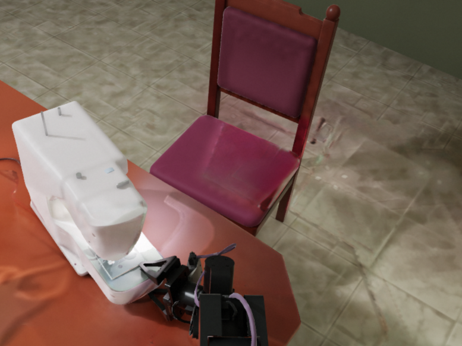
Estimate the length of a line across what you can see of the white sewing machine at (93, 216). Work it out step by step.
Actual size ≈ 43.5 cm
Edges: (46, 110), (132, 302)
Size in the image = √((132 − 46)² + (302 − 110)²) = 210 px
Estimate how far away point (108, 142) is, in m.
1.06
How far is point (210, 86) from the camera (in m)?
2.11
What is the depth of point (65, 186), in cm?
97.7
